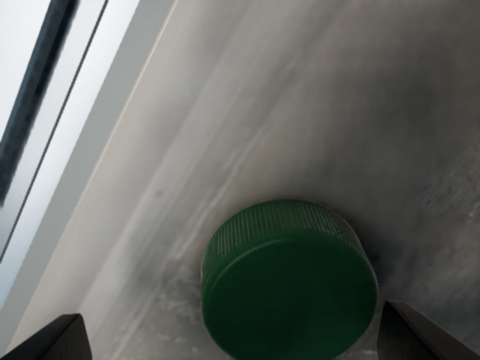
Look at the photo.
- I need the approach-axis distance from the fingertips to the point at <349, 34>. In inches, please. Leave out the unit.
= 0.7
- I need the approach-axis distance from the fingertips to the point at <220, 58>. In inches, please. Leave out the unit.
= 0.7
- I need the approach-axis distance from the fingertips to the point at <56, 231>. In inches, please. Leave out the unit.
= 0.9
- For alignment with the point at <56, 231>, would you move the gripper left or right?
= left
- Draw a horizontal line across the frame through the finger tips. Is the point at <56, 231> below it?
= No
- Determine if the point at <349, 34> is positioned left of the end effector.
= No
